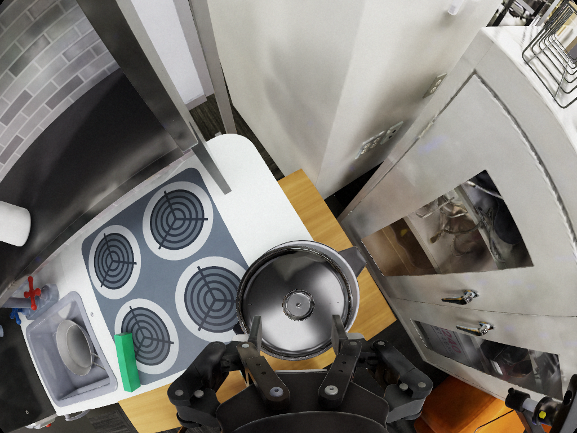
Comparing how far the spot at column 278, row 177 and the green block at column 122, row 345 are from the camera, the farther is the spot at column 278, row 177.
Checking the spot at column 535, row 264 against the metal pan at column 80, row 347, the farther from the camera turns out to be the metal pan at column 80, row 347.
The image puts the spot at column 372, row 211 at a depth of 76.7 cm.
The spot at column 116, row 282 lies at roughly 30.8 cm from the camera.
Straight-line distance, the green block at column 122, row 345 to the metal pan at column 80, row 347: 24.1 cm.
